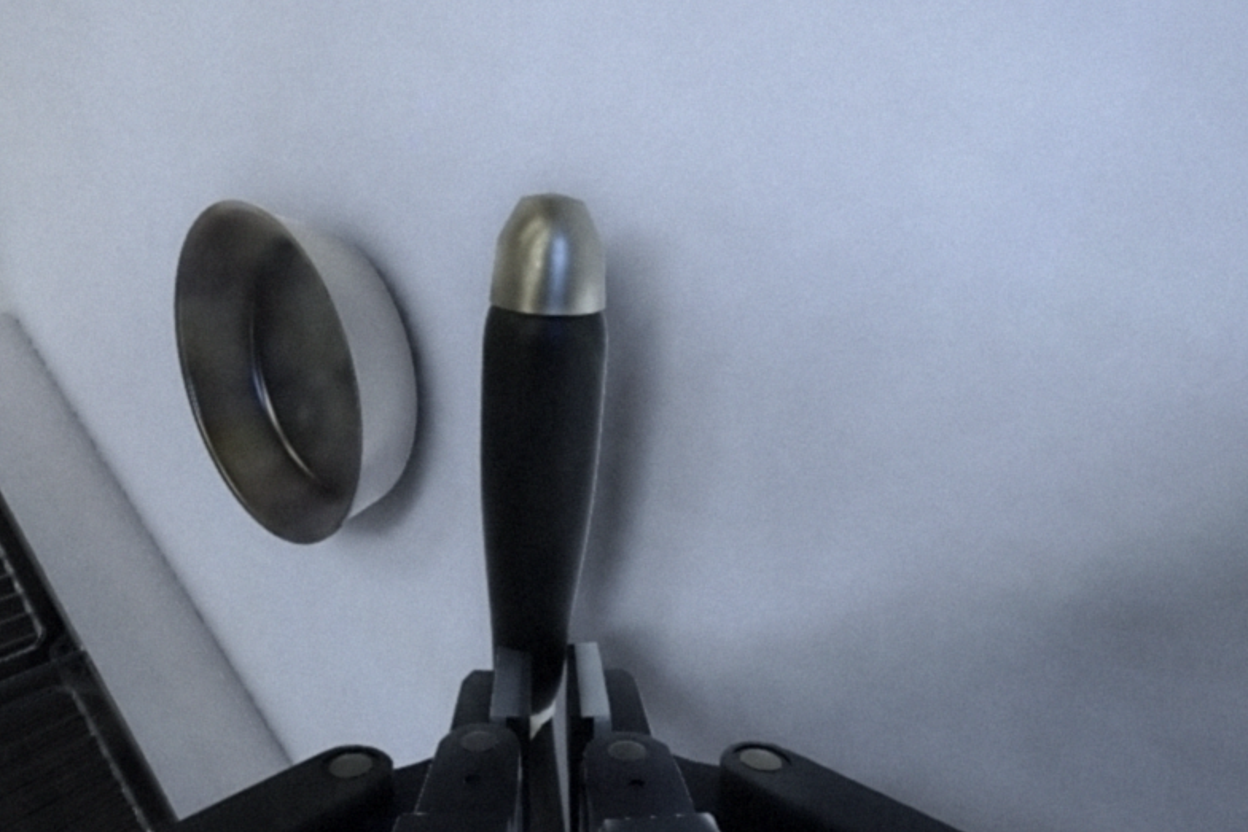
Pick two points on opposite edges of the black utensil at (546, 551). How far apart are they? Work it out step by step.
Actual span: about 1.9 cm
Opposite edges: (483, 549), (584, 553)
Span in the image = sqrt((584 - 483)^2 + (553 - 549)^2) = 101 px
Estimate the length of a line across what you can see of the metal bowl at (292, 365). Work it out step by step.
Actual span: about 8.4 cm
Opposite edges: (247, 202), (343, 523)
Span in the image = sqrt((343 - 247)^2 + (523 - 202)^2) = 335 px
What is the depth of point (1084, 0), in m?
0.081
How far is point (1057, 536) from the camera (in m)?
0.096
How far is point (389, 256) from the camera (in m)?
0.172
